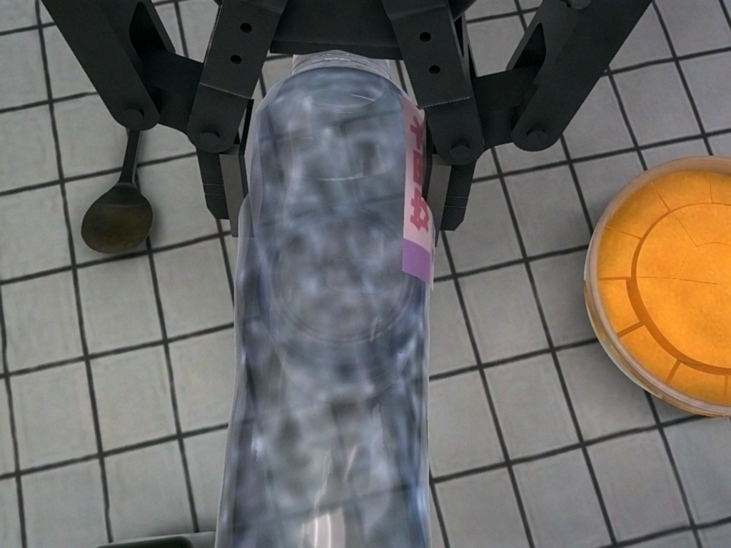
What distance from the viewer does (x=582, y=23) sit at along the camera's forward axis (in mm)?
173

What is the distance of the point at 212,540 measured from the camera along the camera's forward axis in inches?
13.34

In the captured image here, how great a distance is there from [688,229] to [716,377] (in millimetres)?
67

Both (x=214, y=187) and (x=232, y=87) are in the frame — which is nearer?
(x=232, y=87)

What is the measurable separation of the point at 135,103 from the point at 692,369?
0.259m

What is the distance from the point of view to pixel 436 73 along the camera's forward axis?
17.9 cm

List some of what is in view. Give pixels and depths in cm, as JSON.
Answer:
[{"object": "bottle", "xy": [300, 474], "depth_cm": 18.6}, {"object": "spoon", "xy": [125, 212], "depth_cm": 40.8}]

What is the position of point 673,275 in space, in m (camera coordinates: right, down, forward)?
(0.135, 0.000, 0.352)

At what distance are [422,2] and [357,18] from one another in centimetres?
1.9

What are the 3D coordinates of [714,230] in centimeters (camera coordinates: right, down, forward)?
(15.7, -2.0, 36.2)

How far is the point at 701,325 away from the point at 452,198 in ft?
0.576

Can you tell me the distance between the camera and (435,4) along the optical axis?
6.41 inches

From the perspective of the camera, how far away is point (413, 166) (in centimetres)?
22.0

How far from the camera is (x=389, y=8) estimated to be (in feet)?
0.535

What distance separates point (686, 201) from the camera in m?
0.368

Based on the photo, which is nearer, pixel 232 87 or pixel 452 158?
pixel 232 87

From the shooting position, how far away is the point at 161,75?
0.201 m

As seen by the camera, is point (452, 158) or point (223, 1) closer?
point (223, 1)
